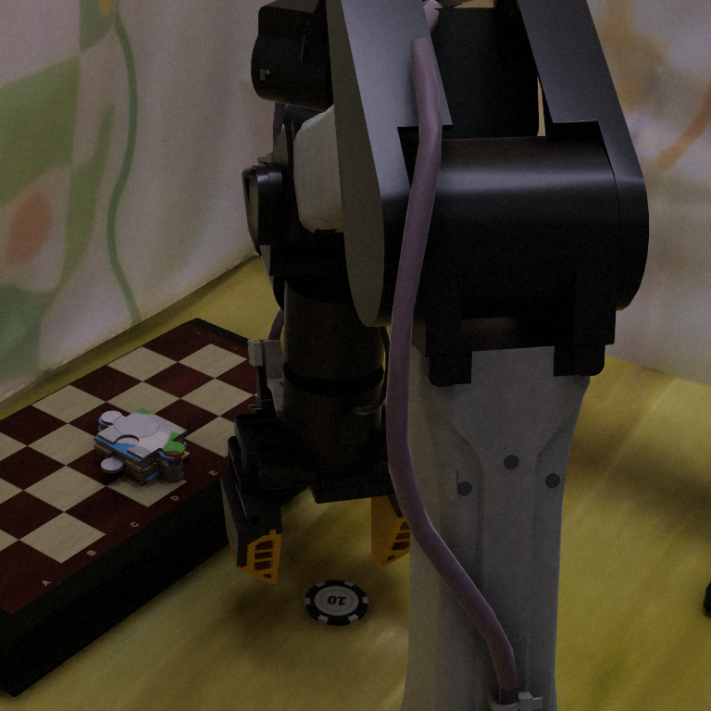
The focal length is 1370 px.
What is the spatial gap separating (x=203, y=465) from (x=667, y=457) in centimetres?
35.0

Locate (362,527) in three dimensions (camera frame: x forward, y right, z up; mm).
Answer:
(930, 5, -116)

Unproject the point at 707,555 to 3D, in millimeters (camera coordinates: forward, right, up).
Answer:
(920, 236, -135)

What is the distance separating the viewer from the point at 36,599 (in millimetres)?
786

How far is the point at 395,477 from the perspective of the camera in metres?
0.438

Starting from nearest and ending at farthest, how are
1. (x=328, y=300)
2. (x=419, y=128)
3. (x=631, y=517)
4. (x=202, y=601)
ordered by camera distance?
(x=419, y=128)
(x=328, y=300)
(x=202, y=601)
(x=631, y=517)

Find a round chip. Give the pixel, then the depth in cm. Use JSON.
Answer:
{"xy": [352, 601], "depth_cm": 85.9}

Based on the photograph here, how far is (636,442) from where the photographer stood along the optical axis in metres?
1.032

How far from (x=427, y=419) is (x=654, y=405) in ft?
2.125

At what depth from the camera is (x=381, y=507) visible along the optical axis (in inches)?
32.71

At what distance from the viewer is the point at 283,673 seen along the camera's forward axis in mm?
808

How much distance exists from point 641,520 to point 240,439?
315 millimetres

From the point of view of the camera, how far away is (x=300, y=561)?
896 millimetres

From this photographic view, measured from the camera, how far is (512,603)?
48.6 cm

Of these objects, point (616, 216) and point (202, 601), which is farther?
point (202, 601)

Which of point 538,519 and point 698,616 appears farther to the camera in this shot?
point 698,616

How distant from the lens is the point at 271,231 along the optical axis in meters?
0.700

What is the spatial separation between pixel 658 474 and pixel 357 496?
310mm
